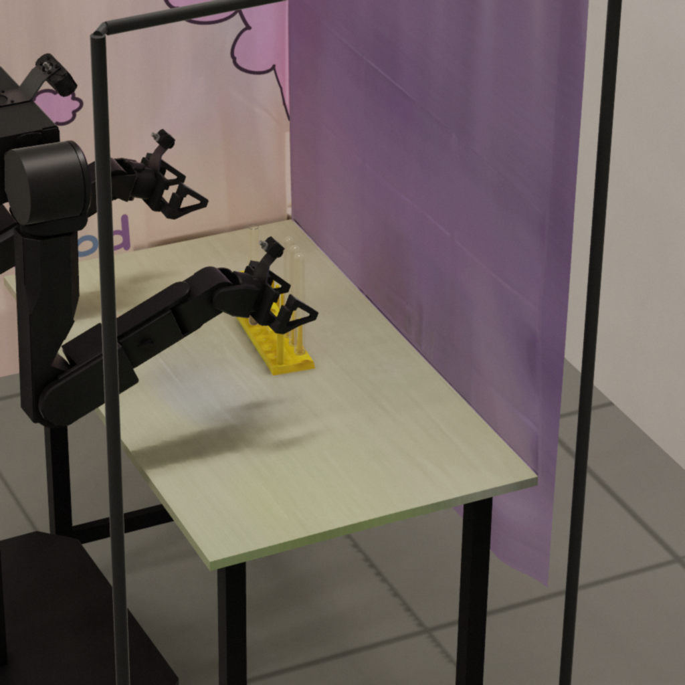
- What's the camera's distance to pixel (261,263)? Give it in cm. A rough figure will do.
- ~421 centimetres
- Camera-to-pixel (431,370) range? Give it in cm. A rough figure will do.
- ~453 centimetres
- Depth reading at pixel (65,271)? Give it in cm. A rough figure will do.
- ~399 centimetres
